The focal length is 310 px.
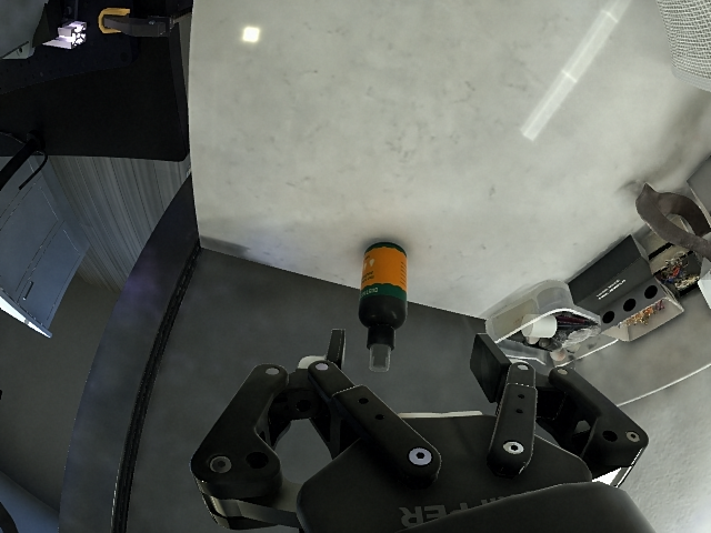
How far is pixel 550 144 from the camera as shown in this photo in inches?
7.57

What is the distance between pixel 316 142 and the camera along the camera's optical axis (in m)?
0.221

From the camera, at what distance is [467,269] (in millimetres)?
332

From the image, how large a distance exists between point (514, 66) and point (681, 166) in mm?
214

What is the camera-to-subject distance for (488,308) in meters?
0.399

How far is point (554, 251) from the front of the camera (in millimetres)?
290

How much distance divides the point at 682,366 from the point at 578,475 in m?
0.436

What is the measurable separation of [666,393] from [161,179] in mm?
2040

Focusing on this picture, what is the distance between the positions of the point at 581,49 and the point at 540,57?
0.108 ft

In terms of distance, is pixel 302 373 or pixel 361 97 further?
pixel 361 97

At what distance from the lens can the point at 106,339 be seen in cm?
26.1

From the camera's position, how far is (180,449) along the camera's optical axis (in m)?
0.234

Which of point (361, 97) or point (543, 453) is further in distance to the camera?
point (361, 97)

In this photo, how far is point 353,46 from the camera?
0.157m

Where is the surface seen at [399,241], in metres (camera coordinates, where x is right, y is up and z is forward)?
(0.044, 0.025, 0.306)

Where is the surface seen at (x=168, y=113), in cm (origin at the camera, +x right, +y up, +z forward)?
(-22.7, 18.6, 29.2)

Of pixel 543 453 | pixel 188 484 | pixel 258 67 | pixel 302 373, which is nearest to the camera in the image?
pixel 543 453

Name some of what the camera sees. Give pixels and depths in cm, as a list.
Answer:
- translucent organizer [558, 291]: 31.9 cm
- brown fabric bag [656, 219]: 18.5 cm
- spray bottle [374, 308]: 26.1 cm
